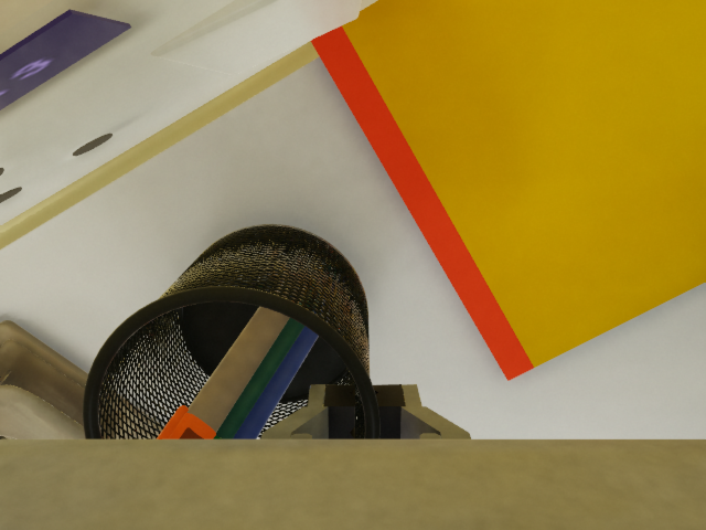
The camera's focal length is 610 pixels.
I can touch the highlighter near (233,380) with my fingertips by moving 0.046 m left, 0.002 m up and 0.012 m forward.
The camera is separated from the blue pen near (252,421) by 0.213 m.
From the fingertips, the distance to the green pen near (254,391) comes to 0.042 m.
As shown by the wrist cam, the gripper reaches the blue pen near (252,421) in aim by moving down.
